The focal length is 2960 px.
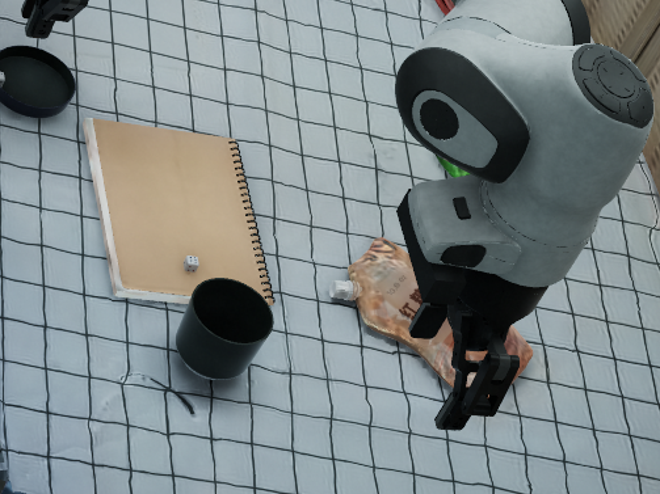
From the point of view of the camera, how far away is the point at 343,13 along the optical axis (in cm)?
297.6

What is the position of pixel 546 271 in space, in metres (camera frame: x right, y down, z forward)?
(0.158, 0.018, 2.160)

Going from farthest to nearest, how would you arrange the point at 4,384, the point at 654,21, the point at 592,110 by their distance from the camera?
the point at 654,21 > the point at 4,384 > the point at 592,110

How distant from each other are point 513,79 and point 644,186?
902 mm

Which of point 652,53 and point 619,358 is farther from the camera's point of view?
point 652,53

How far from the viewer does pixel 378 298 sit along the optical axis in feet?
8.81

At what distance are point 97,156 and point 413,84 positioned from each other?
642mm

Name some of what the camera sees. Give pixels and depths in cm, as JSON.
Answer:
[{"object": "dark cup", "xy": [236, 320], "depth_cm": 258.5}, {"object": "shallow round black container", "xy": [33, 80], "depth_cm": 273.1}, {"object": "brown spiral notebook", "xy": [160, 190], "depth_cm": 268.8}]

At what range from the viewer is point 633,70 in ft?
6.88

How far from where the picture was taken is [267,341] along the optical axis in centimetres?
262.1

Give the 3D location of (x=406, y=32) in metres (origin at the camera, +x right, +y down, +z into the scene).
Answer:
(0.077, -0.218, 2.995)

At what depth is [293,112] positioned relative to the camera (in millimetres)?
2847

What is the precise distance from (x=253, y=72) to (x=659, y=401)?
0.50m

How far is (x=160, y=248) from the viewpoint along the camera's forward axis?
263.7 cm

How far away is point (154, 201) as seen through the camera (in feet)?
8.78

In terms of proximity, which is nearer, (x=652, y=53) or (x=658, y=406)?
(x=658, y=406)

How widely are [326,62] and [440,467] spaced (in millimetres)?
503

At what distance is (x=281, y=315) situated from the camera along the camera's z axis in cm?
265.0
